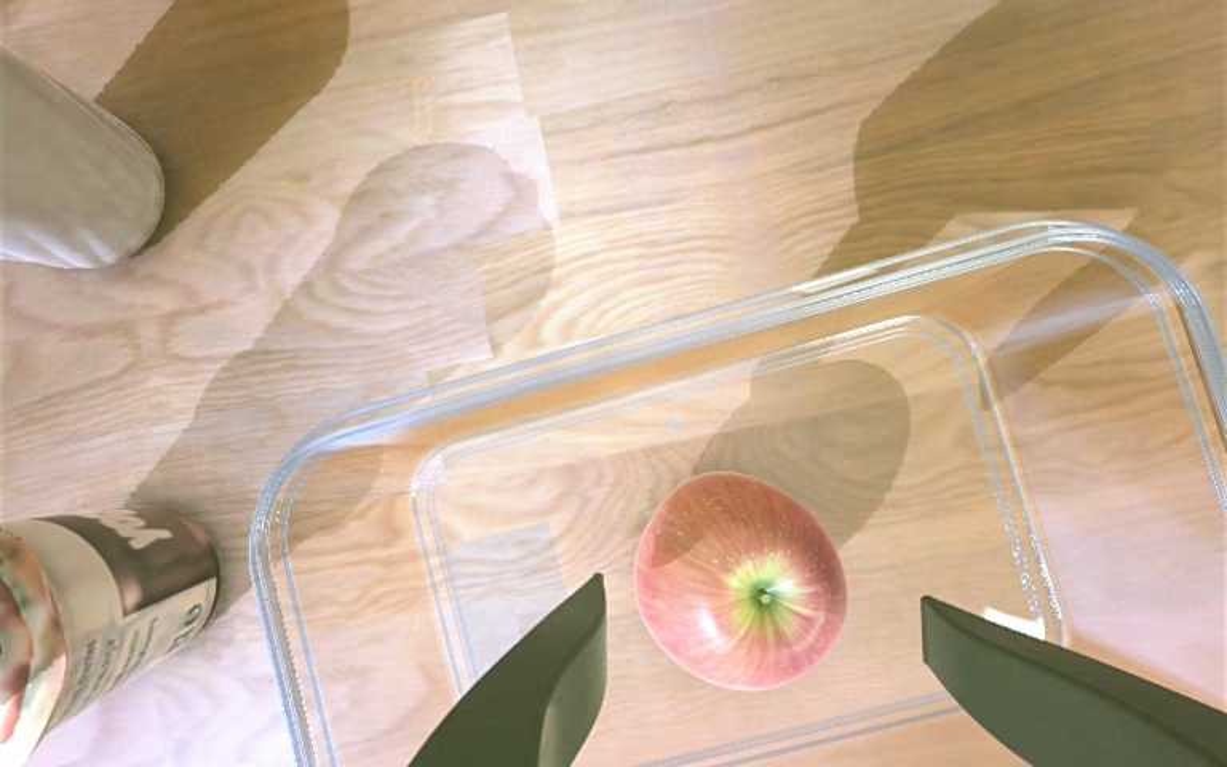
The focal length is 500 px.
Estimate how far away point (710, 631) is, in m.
0.144
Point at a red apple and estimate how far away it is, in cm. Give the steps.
Pixel: (726, 580)
Endpoints: (668, 654), (809, 513)
Size in the image = sqrt((809 - 668)**2 + (654 - 513)**2) = 199 px
True size ~ 6.3 cm
Distance from the camera = focal length * true size / size in the image = 500 * 6.3 / 199 = 15.8 cm
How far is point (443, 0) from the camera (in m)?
0.227
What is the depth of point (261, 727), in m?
0.219
